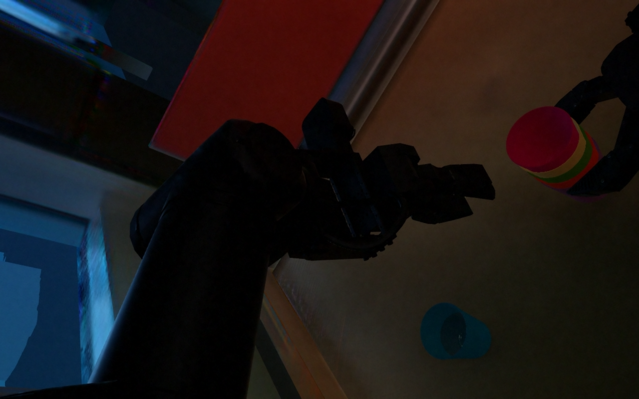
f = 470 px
What is the distance between the camera and point (147, 322)? [centimetres] Number only. Answer: 21.9
What is the distance between the camera and the bright pink cup @ (529, 138)? [centimetres] Number only. Answer: 59.3
What is the distance between the camera and the blue cup @ (443, 321)? [centimetres] Number only. Answer: 71.0
What is the distance between the camera and point (423, 208)? [centimetres] Number only. Answer: 51.8
